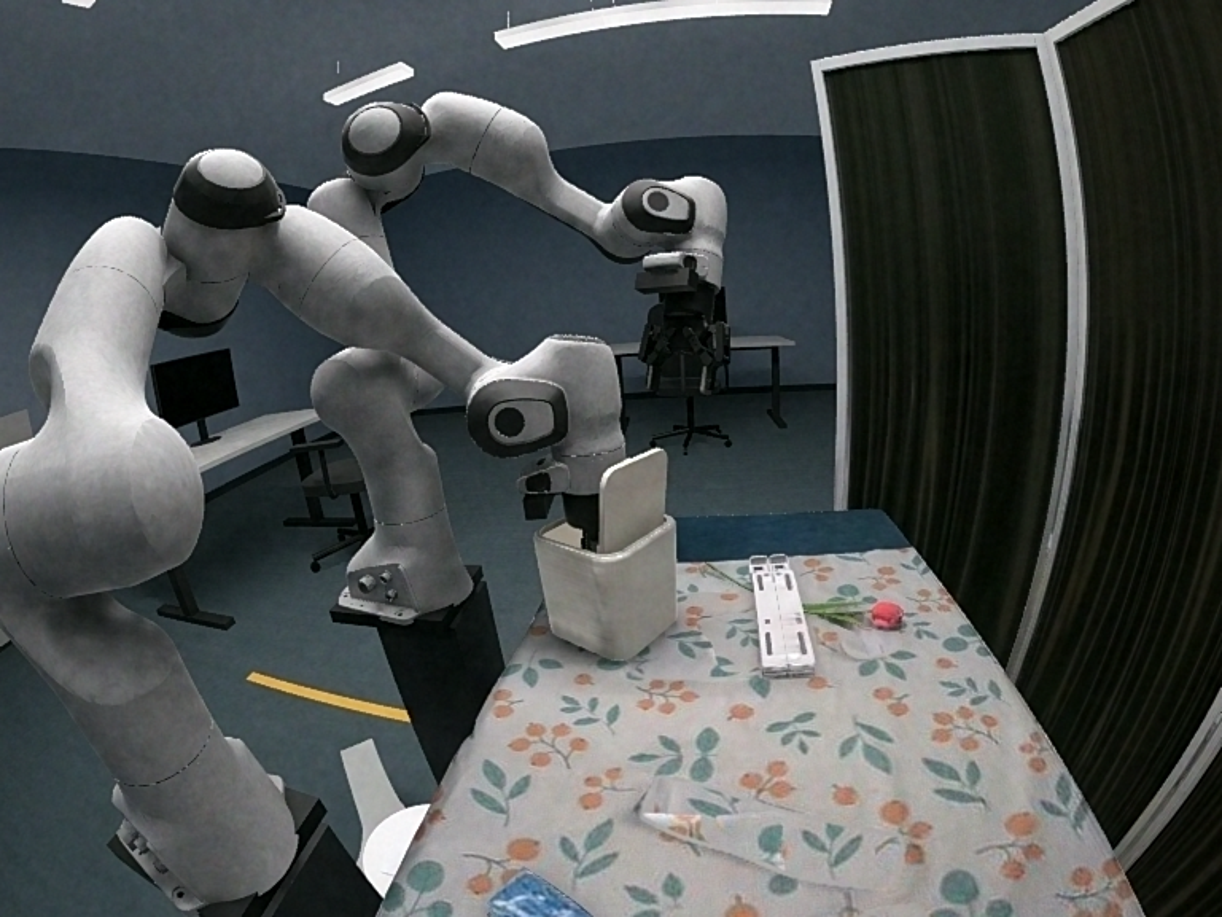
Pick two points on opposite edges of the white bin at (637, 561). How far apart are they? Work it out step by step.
Physical size ~ 17.1 cm
Opposite edges: (539, 568), (676, 549)
Size in pixels = sqrt((676 - 539)**2 + (568 - 549)**2) = 138 px
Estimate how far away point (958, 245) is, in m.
0.871
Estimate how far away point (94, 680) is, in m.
0.212
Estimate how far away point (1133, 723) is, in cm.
53.1
